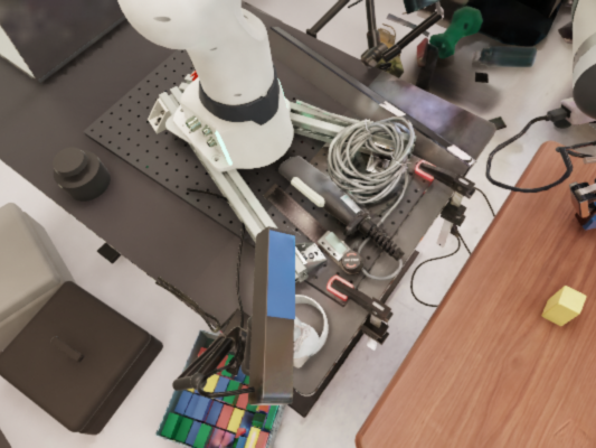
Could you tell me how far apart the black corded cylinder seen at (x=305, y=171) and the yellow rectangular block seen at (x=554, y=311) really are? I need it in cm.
43.1 cm

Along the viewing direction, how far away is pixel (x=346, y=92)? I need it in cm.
91.5 cm

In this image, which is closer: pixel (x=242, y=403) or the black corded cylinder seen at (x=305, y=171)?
the black corded cylinder seen at (x=305, y=171)

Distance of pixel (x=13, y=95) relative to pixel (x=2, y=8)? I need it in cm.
21.8 cm

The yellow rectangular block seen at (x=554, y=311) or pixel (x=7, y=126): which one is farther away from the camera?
pixel (x=7, y=126)

